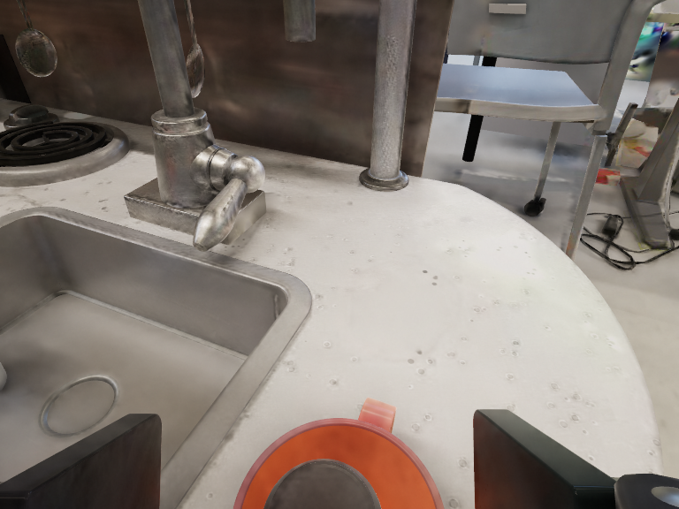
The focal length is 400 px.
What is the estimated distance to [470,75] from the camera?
1084 mm

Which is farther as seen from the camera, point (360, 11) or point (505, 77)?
point (505, 77)

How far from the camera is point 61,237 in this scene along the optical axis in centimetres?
30.2

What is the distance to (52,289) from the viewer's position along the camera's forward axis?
1.061 ft

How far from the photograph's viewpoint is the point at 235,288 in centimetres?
25.4

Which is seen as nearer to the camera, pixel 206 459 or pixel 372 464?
pixel 372 464

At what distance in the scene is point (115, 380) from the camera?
0.262 m

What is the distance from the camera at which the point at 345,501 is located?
0.094 meters

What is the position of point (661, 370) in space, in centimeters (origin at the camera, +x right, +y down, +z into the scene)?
(71.2, 25.7, 88.9)

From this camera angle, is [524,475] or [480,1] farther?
[480,1]

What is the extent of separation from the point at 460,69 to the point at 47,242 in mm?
1132

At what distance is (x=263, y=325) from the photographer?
0.851 feet

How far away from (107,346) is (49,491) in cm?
26.7

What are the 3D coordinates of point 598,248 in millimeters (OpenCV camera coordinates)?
(814, -18, 1266)

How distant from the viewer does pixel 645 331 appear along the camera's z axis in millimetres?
983

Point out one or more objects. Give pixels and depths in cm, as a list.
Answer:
- stove knob [30, 114]: 45.0 cm
- faucet [171, 46]: 23.2 cm
- hanging spoon [34, 62]: 39.5 cm
- chair [535, 92]: 95.9 cm
- tap lever [227, 168]: 26.4 cm

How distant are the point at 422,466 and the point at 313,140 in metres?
0.326

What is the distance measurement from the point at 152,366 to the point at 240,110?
257 millimetres
